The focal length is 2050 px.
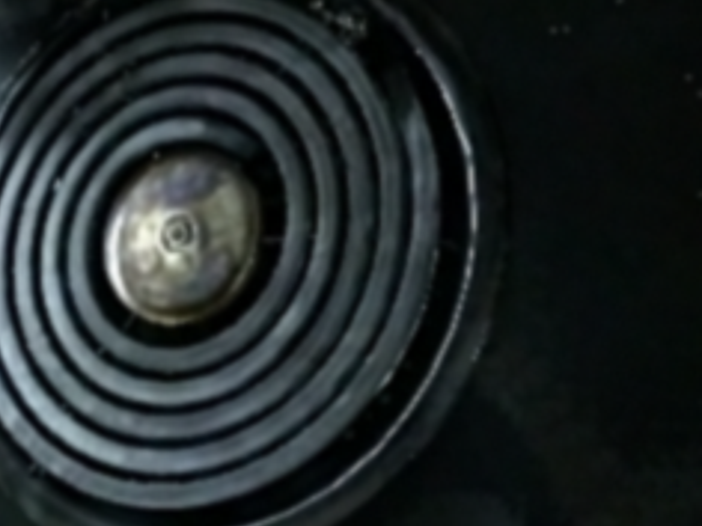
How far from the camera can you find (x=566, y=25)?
0.677 m

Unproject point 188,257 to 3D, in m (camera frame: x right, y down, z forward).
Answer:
(-0.056, -0.002, 0.703)

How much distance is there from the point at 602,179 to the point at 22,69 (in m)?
0.238

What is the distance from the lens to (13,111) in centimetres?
77.0

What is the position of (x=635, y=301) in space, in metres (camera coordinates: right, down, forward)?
(0.088, 0.012, 0.645)

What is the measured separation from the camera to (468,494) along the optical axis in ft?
2.150

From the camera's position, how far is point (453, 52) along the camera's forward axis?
690 millimetres

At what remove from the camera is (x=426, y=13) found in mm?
699

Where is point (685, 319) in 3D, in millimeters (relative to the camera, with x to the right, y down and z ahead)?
(102, 17, 637)

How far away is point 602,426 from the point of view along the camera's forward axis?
64.1 centimetres

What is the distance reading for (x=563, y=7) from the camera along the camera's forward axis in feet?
2.229

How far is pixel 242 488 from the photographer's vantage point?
0.673m

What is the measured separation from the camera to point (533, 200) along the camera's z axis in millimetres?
668
